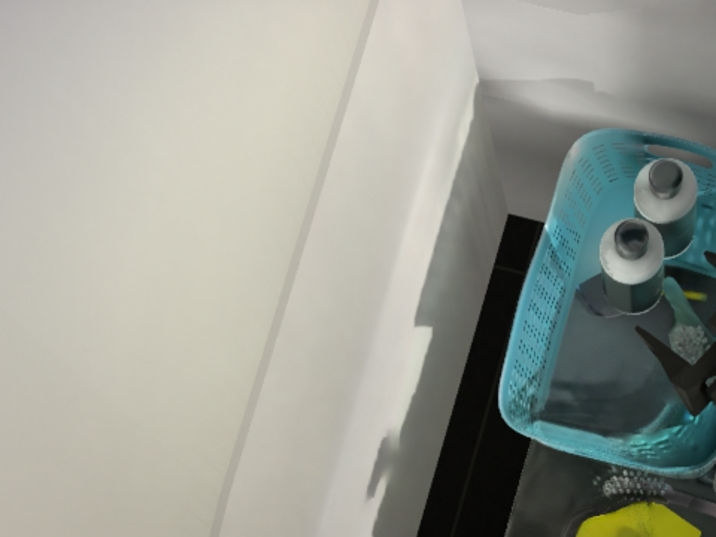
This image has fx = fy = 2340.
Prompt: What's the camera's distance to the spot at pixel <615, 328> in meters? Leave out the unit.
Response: 1.97

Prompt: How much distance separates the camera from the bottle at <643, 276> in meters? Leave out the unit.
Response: 1.85

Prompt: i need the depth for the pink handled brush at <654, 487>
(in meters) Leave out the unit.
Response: 1.94

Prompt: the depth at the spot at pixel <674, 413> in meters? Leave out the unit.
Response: 1.95

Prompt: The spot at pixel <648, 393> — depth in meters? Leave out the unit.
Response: 1.95

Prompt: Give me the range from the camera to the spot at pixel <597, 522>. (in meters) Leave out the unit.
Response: 1.93

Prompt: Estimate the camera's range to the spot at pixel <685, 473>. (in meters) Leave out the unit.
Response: 1.89

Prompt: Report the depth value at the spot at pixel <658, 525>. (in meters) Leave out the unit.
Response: 1.93

